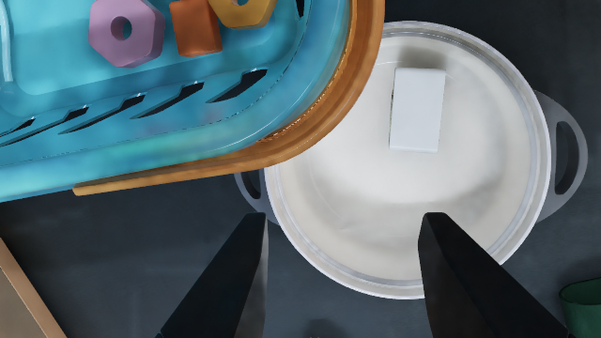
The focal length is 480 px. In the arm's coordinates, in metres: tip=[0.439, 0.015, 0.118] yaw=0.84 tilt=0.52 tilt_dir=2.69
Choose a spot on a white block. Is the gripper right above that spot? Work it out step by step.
White block: at (412, 116)
Going straight down, the gripper lands at: (363, 148)
Gap right in the picture ~ 0.022 m
Gap up in the picture ~ 0.019 m
Picture right, in the arm's axes = (cos(yaw), sin(yaw)) = (cos(0.84), sin(0.84)) = (0.667, 0.745)
Picture up, in the arm's axes = (-sin(yaw), cos(yaw)) = (-0.745, 0.667)
Move = gap right * picture right + gap up * picture up = 0.022 * (0.667, 0.745) + 0.019 * (-0.745, 0.667) = (0.001, 0.029) m
Goal = tip + move = (0.439, 0.015) + (0.001, 0.029) = (0.440, 0.044) m
Distance to move = sqrt(0.001**2 + 0.029**2) = 0.029 m
Lined up (within 0.02 m)? 0.029 >= 0.02, so no
